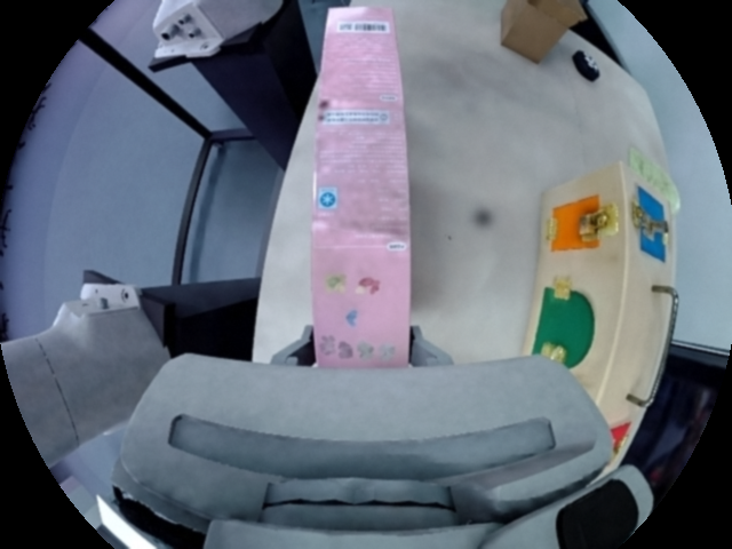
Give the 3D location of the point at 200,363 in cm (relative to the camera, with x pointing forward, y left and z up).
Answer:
(9.9, 7.8, -4.2)

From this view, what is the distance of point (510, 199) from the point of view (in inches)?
10.25

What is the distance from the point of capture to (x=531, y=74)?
0.255 meters

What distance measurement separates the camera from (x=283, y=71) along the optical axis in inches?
12.04

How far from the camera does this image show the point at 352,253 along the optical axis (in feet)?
0.420

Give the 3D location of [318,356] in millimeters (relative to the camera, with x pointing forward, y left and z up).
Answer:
(130, 25, -43)

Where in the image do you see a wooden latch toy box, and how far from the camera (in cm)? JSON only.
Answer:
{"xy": [615, 216], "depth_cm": 14.0}

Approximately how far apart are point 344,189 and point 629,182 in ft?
0.800

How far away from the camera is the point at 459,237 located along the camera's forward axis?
26.1cm

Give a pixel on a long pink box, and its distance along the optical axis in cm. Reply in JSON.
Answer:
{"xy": [361, 154], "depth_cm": 12.6}

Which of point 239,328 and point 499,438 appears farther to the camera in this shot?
point 239,328

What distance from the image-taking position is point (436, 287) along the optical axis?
0.263 m

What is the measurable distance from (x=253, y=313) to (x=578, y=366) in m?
0.491

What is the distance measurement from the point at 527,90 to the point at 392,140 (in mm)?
325

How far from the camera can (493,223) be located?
0.856 feet

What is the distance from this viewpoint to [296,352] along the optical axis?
0.419 ft

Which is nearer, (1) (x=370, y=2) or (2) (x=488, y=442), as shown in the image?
(2) (x=488, y=442)

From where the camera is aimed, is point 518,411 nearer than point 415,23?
Yes

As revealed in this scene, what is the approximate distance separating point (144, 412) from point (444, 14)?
564 mm
